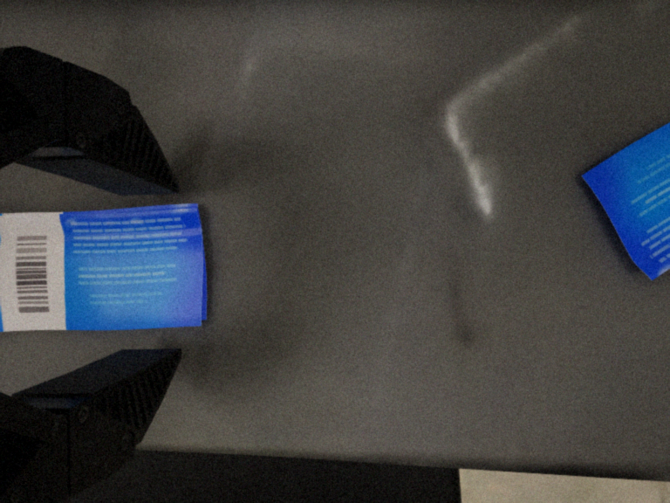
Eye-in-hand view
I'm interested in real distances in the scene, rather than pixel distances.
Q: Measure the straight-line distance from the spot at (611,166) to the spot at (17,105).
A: 0.228 metres
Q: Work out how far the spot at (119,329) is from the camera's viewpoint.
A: I'd estimate 0.207 metres.
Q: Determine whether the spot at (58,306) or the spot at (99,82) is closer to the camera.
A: It's the spot at (99,82).
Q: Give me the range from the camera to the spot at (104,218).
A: Approximately 0.205 metres.
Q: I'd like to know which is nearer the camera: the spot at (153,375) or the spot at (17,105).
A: Looks like the spot at (17,105).
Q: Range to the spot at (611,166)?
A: 0.200 metres, roughly.
